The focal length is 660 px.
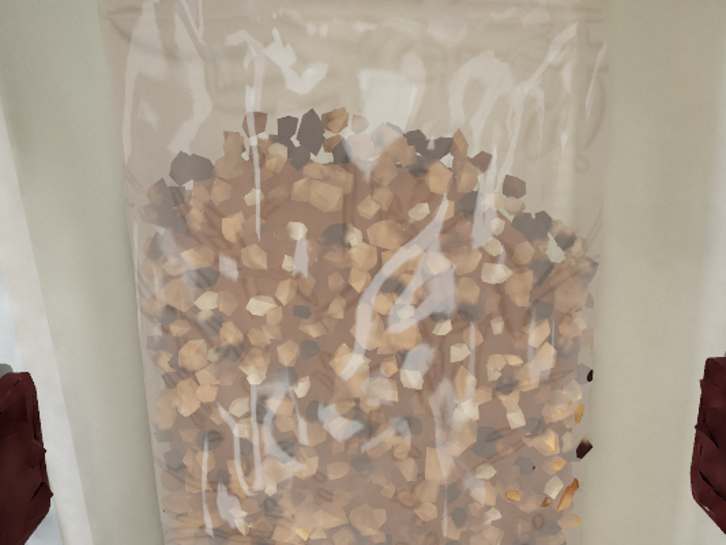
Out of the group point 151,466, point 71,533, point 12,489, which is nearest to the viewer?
point 12,489

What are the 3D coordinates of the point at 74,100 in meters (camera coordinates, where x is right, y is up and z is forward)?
(-0.051, 0.030, 0.115)

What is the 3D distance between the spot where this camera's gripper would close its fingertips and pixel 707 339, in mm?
71

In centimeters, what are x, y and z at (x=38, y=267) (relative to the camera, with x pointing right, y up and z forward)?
(-5.3, 0.1, 10.7)

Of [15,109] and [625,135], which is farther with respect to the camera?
[625,135]

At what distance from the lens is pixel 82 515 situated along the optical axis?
121 millimetres

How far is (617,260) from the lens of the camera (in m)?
0.13

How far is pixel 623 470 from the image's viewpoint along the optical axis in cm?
13.5

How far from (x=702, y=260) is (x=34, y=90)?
112 mm

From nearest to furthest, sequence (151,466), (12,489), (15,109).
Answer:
(12,489) → (15,109) → (151,466)

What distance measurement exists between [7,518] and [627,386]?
11.0 cm

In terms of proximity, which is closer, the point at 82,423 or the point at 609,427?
the point at 82,423

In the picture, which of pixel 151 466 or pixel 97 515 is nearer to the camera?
pixel 97 515

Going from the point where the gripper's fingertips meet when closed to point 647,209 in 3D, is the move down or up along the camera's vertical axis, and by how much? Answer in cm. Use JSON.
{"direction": "up", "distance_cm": 2.9}

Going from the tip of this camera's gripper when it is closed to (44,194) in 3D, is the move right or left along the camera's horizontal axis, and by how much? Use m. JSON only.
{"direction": "left", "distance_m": 0.052}

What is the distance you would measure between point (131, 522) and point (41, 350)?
0.04 metres

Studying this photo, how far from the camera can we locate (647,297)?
0.12 m

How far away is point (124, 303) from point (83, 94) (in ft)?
0.13

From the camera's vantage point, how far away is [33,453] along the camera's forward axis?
68 mm

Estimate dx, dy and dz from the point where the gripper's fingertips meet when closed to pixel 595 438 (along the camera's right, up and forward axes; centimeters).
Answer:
(4.9, -1.8, 6.9)

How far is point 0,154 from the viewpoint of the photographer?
0.10 metres

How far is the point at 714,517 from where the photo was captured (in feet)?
0.23

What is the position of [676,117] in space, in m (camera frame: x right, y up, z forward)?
(0.053, 0.026, 0.112)

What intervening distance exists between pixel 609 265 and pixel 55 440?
0.11 metres

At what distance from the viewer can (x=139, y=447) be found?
0.14 metres

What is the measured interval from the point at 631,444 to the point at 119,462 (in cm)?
10.1

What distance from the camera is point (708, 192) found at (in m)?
0.11
